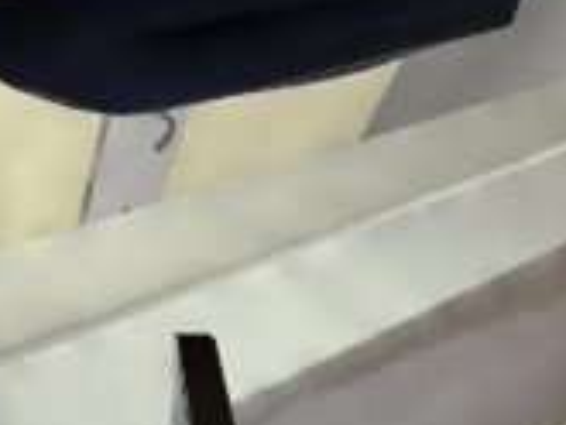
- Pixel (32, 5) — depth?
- 26.7 inches
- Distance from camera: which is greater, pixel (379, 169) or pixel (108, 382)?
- pixel (379, 169)
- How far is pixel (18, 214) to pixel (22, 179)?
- 2.7 inches
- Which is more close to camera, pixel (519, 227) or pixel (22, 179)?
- pixel (519, 227)
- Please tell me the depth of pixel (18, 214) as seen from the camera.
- 40.5 inches
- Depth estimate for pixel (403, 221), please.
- 11.3 inches
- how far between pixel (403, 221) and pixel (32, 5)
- 20.2 inches
